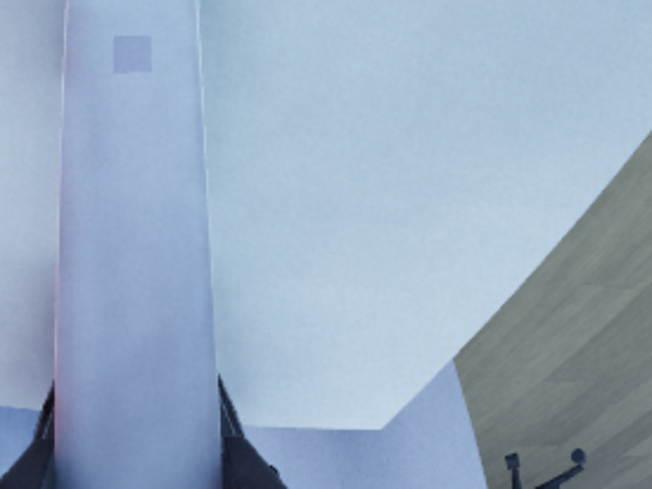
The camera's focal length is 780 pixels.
point (427, 174) depth beyond point (337, 5) (centimetres) = 5.0
point (169, 141) distance to camera (centimetres) = 11.3
real distance point (105, 362) to point (427, 174) (centimetres) = 13.4
point (105, 362) camera distance (centimetres) = 10.0
depth order point (316, 13) vs point (375, 343) - farther = point (375, 343)
lens-to-point (465, 243) distance (centimetres) = 24.5
